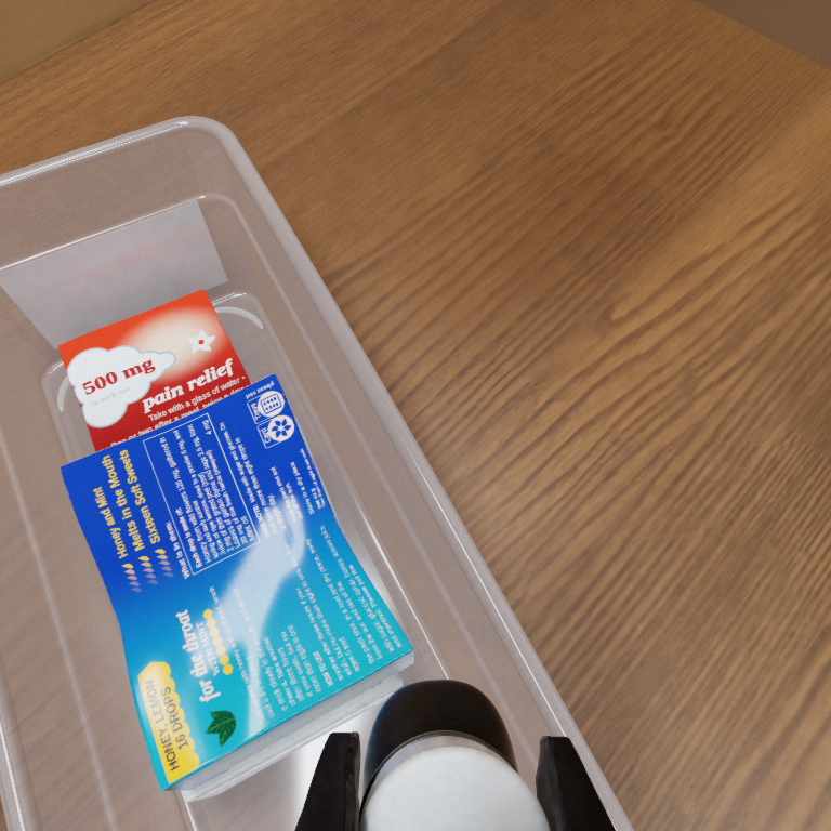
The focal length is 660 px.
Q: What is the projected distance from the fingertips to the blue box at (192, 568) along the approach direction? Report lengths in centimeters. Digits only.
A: 9.1
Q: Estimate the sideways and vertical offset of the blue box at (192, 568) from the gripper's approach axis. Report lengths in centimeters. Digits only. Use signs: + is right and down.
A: (-7.7, 4.4)
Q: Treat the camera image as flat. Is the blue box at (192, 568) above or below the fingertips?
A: above
